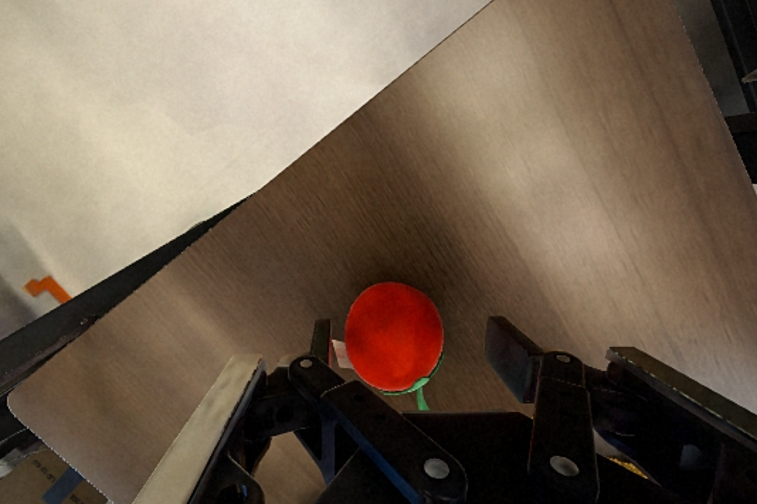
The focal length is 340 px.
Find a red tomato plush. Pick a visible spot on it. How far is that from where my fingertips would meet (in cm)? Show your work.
Where the fingertips would meet: at (405, 329), depth ≈ 17.0 cm
Red tomato plush: at (406, 333), depth ≈ 15.2 cm
Ahead = object depth - fingertip depth = 15.2 - 17.0 = -1.8 cm
Right of the fingertips ≈ -0.2 cm
Down from the fingertips ≈ -0.1 cm
Straight-line distance = sqrt(ahead^2 + right^2 + down^2) = sqrt((-1.8)^2 + (-0.2)^2 + (-0.1)^2) = 1.8 cm
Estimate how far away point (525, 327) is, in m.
0.196
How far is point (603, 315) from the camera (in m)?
0.191
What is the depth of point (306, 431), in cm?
11.5
